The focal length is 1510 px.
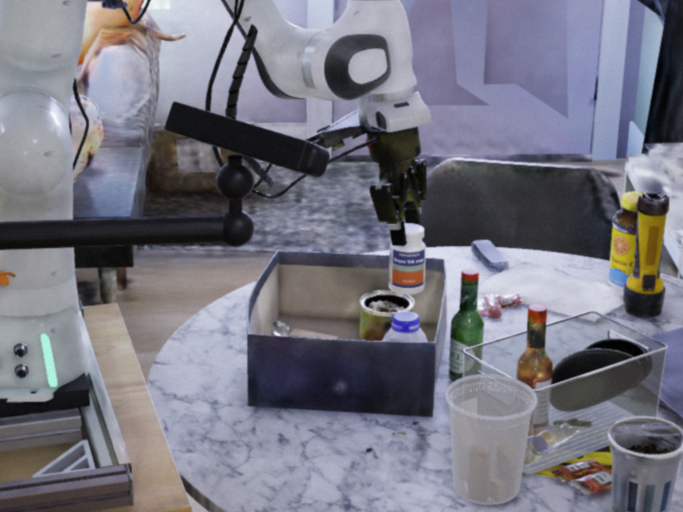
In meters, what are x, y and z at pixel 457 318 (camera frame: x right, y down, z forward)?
(0.170, 0.091, 2.213)

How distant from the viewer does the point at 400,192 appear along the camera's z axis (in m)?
2.154

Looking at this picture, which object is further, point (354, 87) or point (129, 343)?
point (129, 343)

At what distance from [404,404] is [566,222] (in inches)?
39.58

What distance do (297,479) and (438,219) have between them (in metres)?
1.183

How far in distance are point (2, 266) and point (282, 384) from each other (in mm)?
450

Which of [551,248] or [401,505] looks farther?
[551,248]

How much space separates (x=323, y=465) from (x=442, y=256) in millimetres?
746

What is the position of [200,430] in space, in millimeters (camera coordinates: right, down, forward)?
(-197, 243, 2110)

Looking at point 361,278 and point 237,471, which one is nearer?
point 237,471

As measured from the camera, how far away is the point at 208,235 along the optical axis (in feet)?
4.898

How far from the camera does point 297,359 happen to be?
2133 millimetres

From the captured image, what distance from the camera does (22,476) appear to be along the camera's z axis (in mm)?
1895

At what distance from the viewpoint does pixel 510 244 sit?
3087 millimetres

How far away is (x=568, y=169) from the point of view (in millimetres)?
2973

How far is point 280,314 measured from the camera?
8.028 feet

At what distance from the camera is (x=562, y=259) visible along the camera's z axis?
268.6 cm
